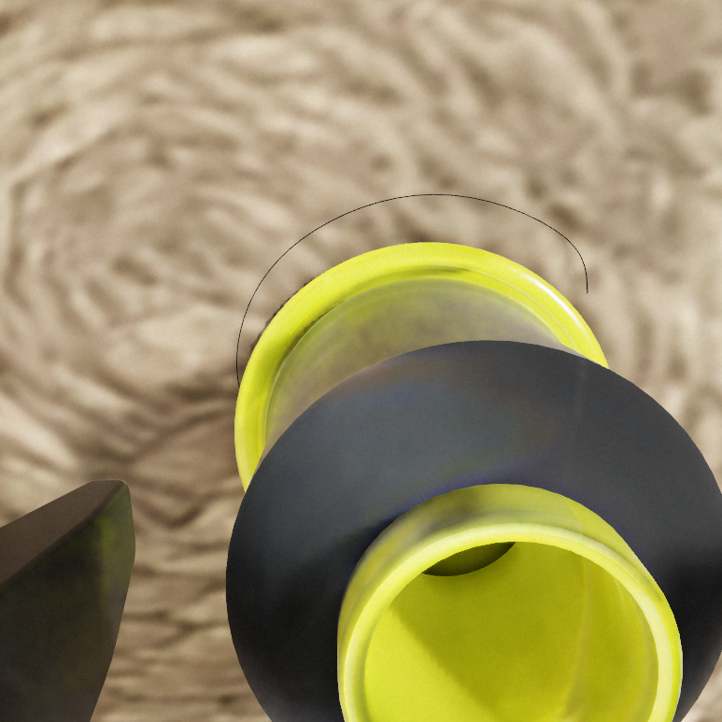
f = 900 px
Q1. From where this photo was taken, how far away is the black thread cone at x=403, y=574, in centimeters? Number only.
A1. 7.2

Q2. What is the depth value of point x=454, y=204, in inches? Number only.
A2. 5.8

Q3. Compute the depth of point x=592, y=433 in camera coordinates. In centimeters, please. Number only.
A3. 8.2

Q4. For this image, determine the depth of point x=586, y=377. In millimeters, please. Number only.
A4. 86

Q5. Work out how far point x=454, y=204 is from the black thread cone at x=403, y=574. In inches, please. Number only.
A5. 3.5

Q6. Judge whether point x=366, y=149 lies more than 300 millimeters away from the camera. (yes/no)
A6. No.

